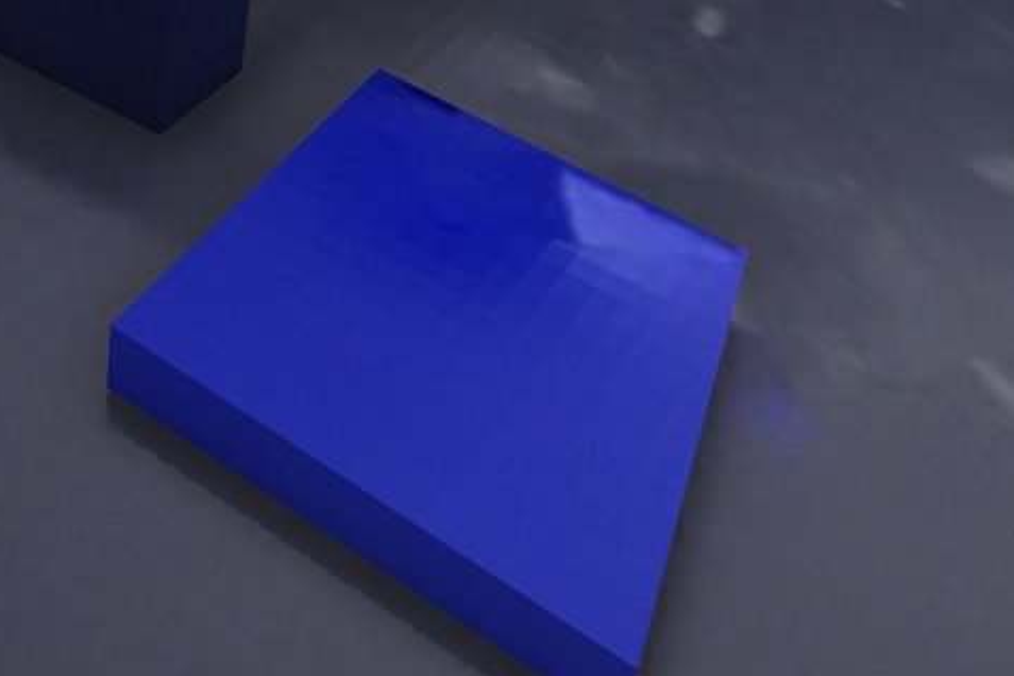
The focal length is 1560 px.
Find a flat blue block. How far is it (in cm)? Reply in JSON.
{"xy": [445, 262], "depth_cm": 15.0}
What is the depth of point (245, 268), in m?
0.14
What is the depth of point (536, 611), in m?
0.12
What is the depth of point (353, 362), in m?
0.14
